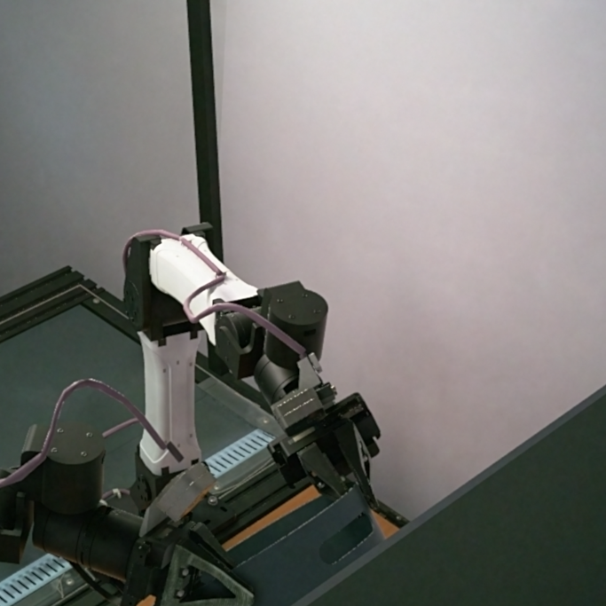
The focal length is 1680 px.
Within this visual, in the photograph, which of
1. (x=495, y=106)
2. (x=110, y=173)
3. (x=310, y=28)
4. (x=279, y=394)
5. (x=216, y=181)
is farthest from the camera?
(x=110, y=173)

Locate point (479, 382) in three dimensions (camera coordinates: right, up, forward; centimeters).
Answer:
(22.0, -10.0, 209.5)

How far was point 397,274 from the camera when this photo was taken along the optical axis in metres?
2.124

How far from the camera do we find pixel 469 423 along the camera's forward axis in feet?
7.011

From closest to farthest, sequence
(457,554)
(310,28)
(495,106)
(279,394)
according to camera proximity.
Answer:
(457,554) → (279,394) → (495,106) → (310,28)

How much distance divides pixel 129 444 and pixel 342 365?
0.316 m

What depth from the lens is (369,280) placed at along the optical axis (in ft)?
7.109

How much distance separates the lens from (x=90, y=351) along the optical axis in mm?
2482

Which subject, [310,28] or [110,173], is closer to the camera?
[310,28]

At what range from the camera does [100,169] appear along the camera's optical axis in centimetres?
249.2

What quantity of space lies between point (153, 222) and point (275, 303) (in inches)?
34.49

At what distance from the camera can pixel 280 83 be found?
7.025ft

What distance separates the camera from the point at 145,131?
7.809 ft

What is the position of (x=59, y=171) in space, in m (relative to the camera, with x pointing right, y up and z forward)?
(-0.371, 0.201, 2.570)

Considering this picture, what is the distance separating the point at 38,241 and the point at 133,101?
41.1 cm

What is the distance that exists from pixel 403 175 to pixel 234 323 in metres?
0.447

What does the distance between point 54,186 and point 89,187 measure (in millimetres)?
90

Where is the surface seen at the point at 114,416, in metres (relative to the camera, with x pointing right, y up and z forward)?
(-0.264, -0.160, 2.364)

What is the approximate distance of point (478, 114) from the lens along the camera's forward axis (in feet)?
6.314

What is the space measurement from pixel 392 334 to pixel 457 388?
0.376 ft

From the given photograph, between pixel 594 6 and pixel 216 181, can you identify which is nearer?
pixel 594 6

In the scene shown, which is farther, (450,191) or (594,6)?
(450,191)

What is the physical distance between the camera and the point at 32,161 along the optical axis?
2612mm
